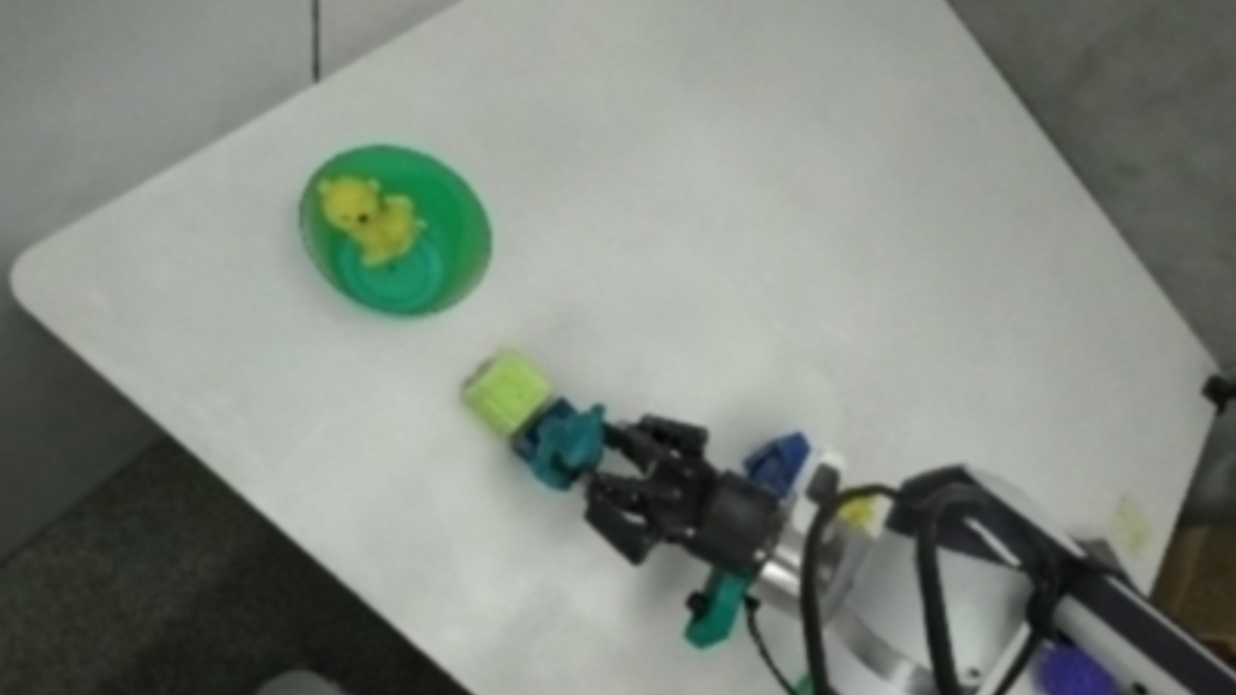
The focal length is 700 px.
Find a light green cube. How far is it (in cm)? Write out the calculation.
Location: (511, 390)
Endpoints: (485, 372), (527, 415)
Size in the image = sqrt((527 - 485)**2 + (415 - 372)**2) = 60 px
True size ~ 5.3 cm
Distance from the camera = focal length * true size / size in the image = 700 * 5.3 / 60 = 61.8 cm
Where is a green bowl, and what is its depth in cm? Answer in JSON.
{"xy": [443, 245], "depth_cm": 66.5}
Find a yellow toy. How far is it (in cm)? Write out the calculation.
Location: (356, 205)
Endpoints: (354, 179), (392, 255)
Size in the image = sqrt((392 - 354)**2 + (255 - 179)**2) = 85 px
True size ~ 7.2 cm
Distance from the camera = focal length * true size / size in the image = 700 * 7.2 / 85 = 59.3 cm
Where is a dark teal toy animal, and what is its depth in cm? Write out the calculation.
Location: (588, 430)
Endpoints: (537, 445), (601, 449)
Size in the image = sqrt((601 - 537)**2 + (449 - 445)**2) = 64 px
True size ~ 5.2 cm
Distance from the camera = focal length * true size / size in the image = 700 * 5.2 / 64 = 56.9 cm
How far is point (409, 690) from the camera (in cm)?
116.7
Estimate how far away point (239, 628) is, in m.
1.081
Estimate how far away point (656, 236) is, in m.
0.790
